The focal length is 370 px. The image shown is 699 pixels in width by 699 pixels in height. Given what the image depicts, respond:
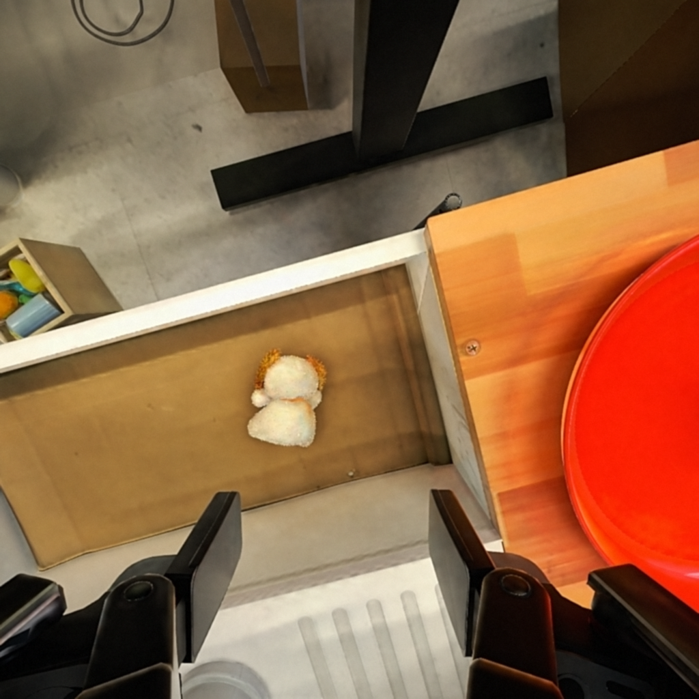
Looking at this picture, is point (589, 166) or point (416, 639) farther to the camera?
point (589, 166)

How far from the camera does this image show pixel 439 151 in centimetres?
67.5

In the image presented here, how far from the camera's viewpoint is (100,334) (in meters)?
0.18

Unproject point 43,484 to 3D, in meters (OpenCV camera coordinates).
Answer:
(-0.226, 0.100, 0.275)

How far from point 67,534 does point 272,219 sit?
57.7cm

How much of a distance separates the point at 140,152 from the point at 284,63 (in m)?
0.33

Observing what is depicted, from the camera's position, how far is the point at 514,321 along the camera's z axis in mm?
171

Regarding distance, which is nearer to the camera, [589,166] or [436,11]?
[436,11]

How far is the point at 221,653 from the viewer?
195 mm

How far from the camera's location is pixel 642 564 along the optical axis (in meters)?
0.18

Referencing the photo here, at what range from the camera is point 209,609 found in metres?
0.09

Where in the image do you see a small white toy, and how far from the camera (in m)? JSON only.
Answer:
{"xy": [287, 394], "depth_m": 0.235}

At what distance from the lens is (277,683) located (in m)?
0.20

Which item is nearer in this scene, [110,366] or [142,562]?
[142,562]

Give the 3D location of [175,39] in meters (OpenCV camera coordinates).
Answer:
(-0.307, -0.546, 0.657)

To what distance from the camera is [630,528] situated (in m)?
0.18

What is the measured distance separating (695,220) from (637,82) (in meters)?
0.48

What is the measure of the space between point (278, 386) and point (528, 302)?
14.8 cm
